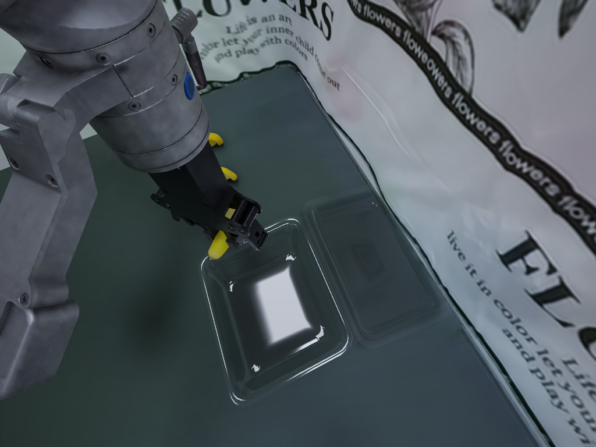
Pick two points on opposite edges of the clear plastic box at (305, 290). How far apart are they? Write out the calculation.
True size ≈ 23.7 cm
Opposite edges: (213, 332), (416, 241)
Apparent size = sqrt((416 - 213)^2 + (332 - 241)^2) = 222 px
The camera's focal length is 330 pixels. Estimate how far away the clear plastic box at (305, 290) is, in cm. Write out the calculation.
Depth = focal length * true size / apparent size = 330 * 23.7 / 222 = 35.2 cm
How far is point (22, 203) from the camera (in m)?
0.138
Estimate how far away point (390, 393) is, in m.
0.329
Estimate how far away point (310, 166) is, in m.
0.462
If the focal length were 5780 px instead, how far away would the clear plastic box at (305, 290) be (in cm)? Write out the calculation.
Depth = focal length * true size / apparent size = 5780 * 23.7 / 222 = 617.1 cm
